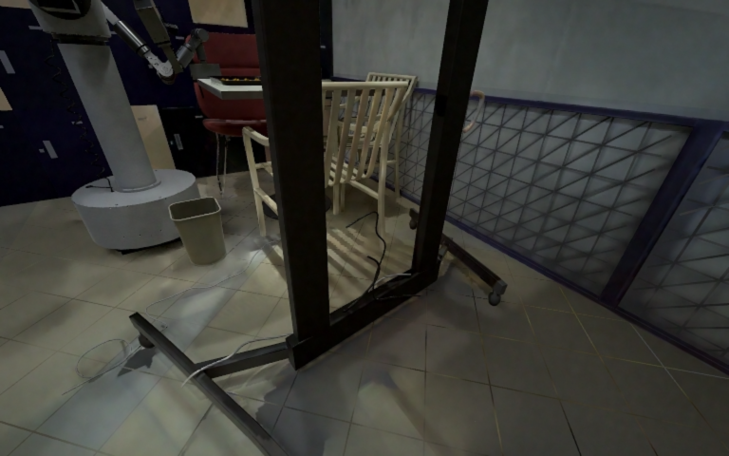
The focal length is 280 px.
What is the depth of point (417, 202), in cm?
201.8
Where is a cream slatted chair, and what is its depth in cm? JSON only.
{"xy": [382, 127], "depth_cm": 119.5}
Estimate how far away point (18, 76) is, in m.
1.611
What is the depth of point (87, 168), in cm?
193.7
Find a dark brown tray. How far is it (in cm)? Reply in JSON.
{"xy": [239, 82], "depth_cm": 134.2}
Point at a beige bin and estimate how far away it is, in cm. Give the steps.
Position in the image: (195, 222)
Endpoints: (192, 199), (205, 265)
Apparent size = sqrt((205 - 192)^2 + (265 - 199)^2) = 67 px
Physical size: about 32.1 cm
Distance = focal length * physical size / apparent size = 280 * 32.1 / 67 = 134.1 cm
